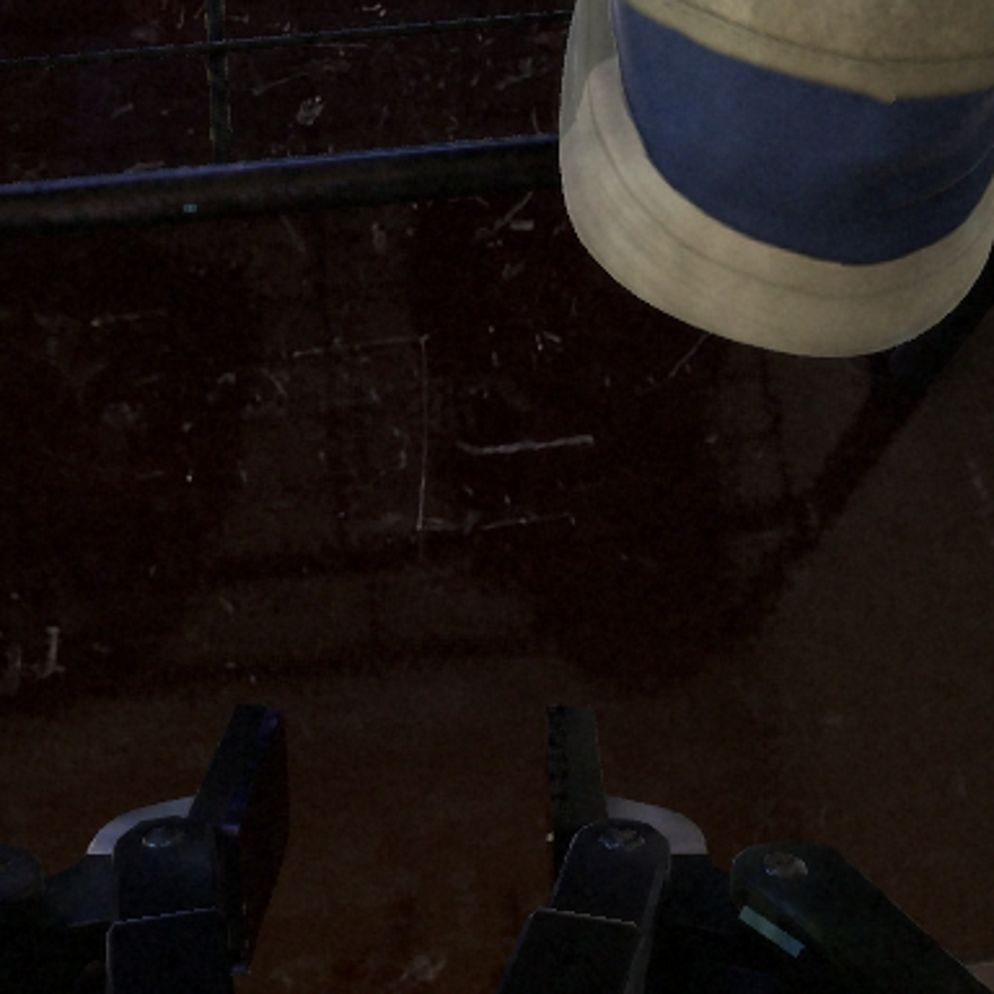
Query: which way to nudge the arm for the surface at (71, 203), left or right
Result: left
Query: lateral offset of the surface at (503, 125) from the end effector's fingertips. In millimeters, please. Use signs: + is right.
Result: +13
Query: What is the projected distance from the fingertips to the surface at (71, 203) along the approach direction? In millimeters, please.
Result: 114
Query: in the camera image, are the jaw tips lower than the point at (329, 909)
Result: no
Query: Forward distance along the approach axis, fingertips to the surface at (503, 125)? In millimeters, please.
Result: 304
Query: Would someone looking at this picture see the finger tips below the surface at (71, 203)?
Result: yes
